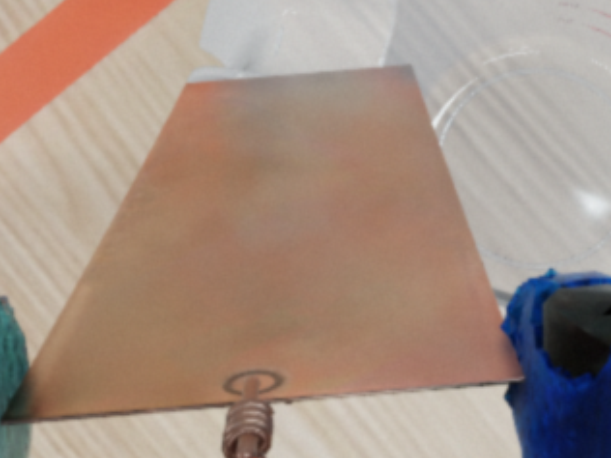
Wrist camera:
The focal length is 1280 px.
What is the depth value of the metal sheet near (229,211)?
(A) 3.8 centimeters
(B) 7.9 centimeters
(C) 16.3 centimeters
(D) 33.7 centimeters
(C)
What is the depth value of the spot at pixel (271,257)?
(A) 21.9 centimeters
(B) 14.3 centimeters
(B)
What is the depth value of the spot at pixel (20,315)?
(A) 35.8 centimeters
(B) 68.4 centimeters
(A)
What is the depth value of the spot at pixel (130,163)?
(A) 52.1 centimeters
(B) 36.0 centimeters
(B)
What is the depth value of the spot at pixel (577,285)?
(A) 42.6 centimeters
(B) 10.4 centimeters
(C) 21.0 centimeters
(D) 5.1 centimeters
(B)
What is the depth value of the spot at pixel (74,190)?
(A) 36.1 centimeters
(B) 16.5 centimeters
(A)
